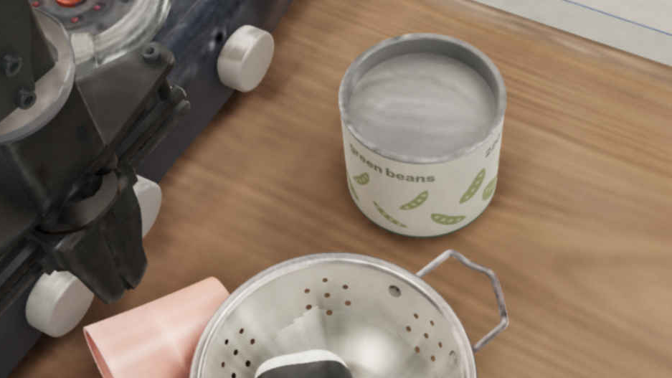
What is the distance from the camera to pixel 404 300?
40.3cm

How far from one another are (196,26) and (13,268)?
0.18 metres

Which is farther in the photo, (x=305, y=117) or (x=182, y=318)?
(x=305, y=117)

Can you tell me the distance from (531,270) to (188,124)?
15.8cm

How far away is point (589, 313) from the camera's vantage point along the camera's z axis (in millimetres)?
430

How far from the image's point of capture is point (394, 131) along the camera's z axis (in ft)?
1.41

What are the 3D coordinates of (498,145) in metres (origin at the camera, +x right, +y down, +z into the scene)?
(0.064, -0.017, 0.431)

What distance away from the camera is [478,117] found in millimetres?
430

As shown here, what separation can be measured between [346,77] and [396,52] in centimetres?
2.7

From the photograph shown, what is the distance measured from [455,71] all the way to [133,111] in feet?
0.54

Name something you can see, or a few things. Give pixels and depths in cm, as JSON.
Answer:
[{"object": "silver strainer", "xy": [276, 299], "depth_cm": 40.7}]

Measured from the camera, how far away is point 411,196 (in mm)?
428

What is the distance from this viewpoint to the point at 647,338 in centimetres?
42.2

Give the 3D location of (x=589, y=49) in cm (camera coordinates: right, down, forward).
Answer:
(11.7, -6.4, 50.7)

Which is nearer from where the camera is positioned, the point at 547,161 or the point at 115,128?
the point at 115,128

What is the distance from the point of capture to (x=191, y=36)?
463mm

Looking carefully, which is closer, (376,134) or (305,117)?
(376,134)

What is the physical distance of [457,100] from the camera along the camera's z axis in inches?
17.14
